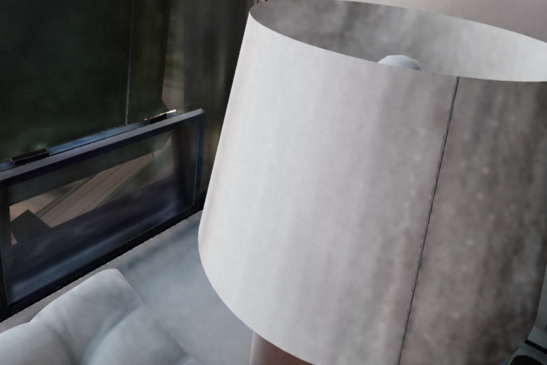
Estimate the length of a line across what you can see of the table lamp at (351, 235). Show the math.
True size ≈ 21.3 cm
Edge pixels: (204, 207), (544, 273)
Apparent size = √((544 - 204)² + (273 - 207)²) = 346 px
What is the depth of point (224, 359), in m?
0.428
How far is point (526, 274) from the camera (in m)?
0.250
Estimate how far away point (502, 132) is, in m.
0.210
